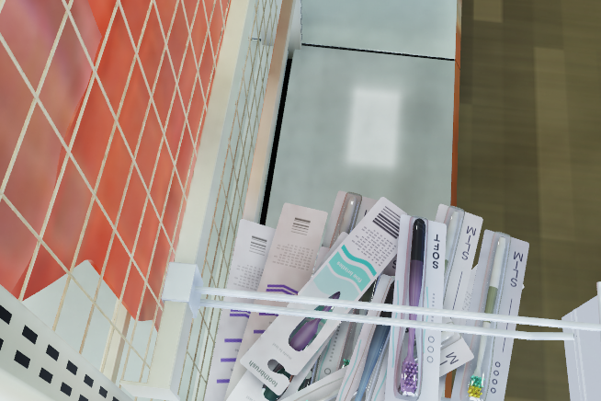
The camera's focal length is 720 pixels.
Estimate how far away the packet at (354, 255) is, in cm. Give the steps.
Physical size ≈ 5.2 cm
Endpoints: (340, 243), (377, 276)
Apparent size = √((377 - 340)² + (276 - 243)²) = 50 px
Distance = focal length × physical size / apparent size = 720 × 5.2 / 50 = 74.9 cm
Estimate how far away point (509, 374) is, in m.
1.371
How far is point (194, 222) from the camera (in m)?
0.488
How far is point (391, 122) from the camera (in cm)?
147.3
